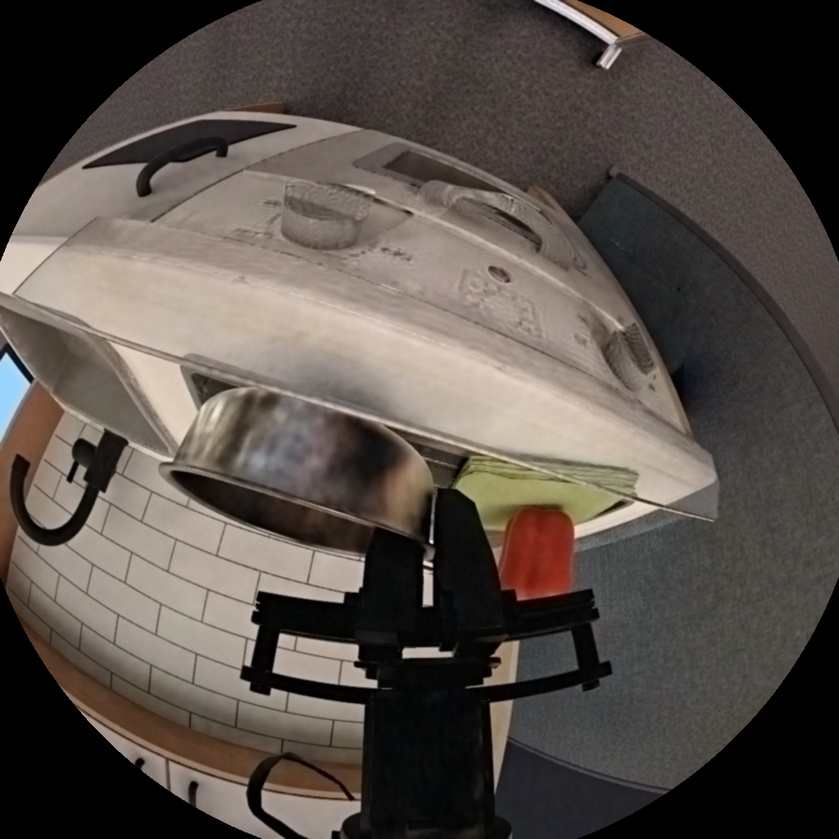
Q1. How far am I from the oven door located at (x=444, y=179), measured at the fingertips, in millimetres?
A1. 293

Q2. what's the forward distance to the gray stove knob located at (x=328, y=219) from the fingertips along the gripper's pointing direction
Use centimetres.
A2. 5.8

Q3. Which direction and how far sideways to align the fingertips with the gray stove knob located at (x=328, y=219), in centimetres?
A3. left by 3.7

